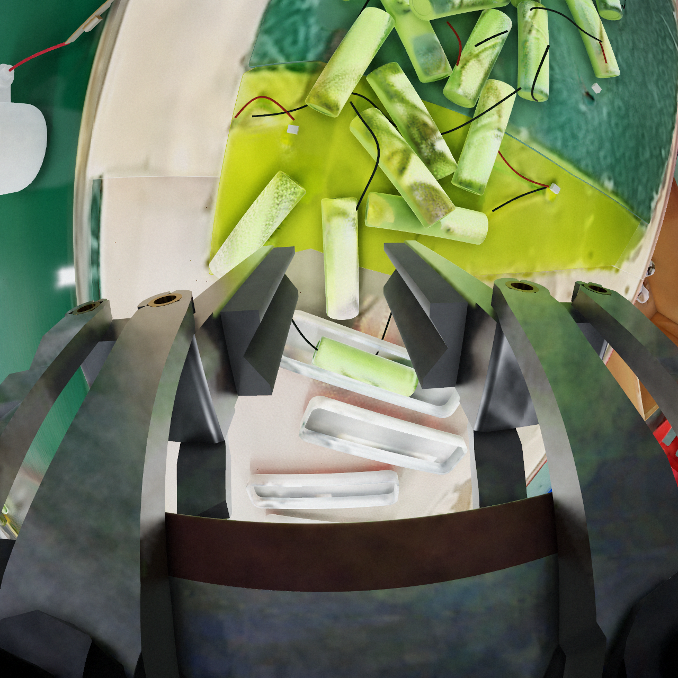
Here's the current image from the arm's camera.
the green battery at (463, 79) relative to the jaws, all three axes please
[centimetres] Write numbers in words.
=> Five centimetres to the right, eight centimetres up, two centimetres forward.
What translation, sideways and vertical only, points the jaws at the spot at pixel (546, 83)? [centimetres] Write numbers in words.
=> Nine centimetres to the right, nine centimetres up.
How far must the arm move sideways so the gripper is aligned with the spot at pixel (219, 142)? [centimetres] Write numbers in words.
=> Five centimetres to the left.
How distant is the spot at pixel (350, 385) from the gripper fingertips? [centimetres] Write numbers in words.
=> Seven centimetres.
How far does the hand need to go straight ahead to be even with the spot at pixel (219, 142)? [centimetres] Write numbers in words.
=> Three centimetres.
